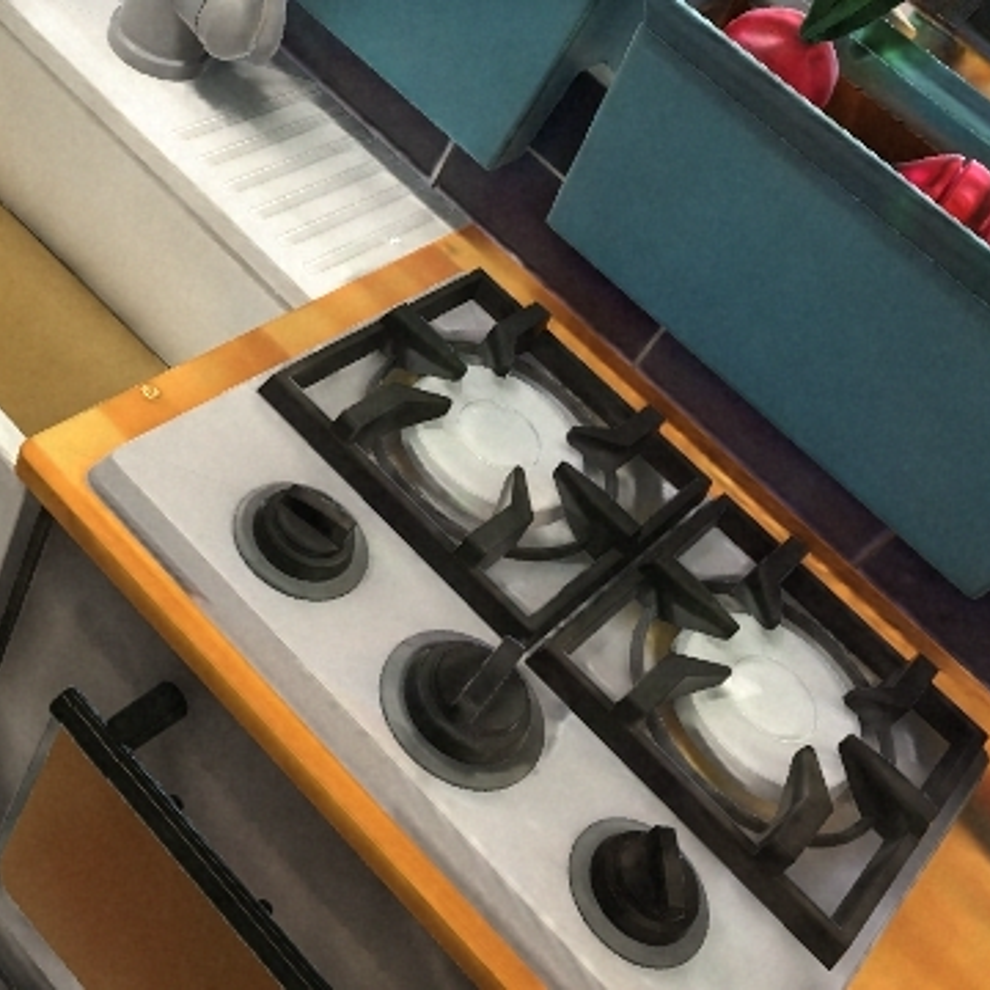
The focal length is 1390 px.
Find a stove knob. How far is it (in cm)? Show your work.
Location: (457, 697)
Edge pixels: (407, 709), (530, 698)
Size in pixels = √((530 - 407)² + (709 - 698)²) = 123 px
Real size ≈ 4.1 cm
Distance = focal length · real size / size in pixels = 1390 · 4.1 / 123 = 46.3 cm
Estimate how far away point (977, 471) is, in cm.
51.4
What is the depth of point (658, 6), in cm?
51.4
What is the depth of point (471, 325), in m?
0.592
